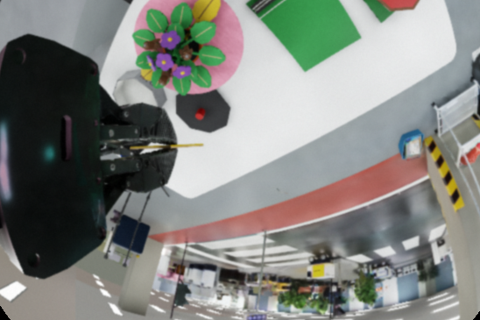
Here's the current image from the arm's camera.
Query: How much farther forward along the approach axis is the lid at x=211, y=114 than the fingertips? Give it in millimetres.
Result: approx. 328mm
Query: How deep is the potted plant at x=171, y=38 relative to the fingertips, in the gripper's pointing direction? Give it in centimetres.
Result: approx. 2.3cm
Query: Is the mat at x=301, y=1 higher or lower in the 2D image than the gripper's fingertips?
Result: higher
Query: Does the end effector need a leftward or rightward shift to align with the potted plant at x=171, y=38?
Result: left
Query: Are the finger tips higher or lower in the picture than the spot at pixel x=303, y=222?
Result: higher
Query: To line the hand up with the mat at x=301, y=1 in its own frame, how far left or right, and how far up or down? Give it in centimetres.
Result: 17.3cm right, 26.9cm up
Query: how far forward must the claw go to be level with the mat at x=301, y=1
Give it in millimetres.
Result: approx. 122mm
